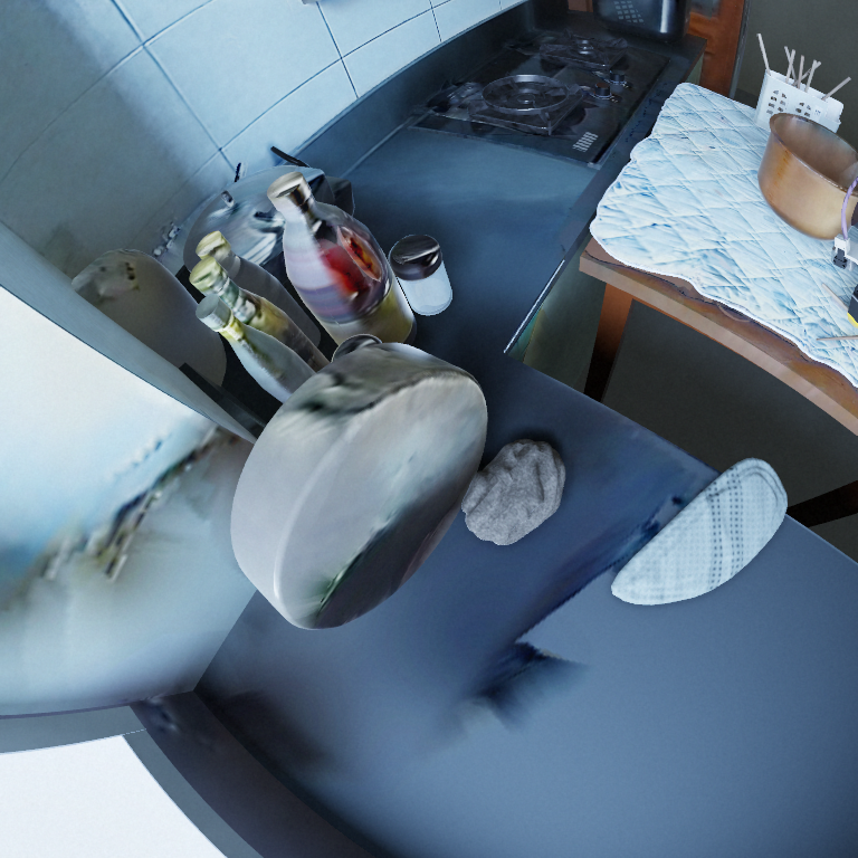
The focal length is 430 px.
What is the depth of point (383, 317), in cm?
51.3
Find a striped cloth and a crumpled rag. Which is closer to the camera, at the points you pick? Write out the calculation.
Striped cloth: at (737, 522), depth ≈ 40.7 cm
Crumpled rag: at (498, 509), depth ≈ 46.0 cm
Depths: 40.7 < 46.0
Closer to the camera: striped cloth
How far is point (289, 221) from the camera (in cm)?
38.4
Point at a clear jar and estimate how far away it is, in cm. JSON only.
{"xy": [425, 254], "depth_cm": 51.7}
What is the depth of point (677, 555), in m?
0.417
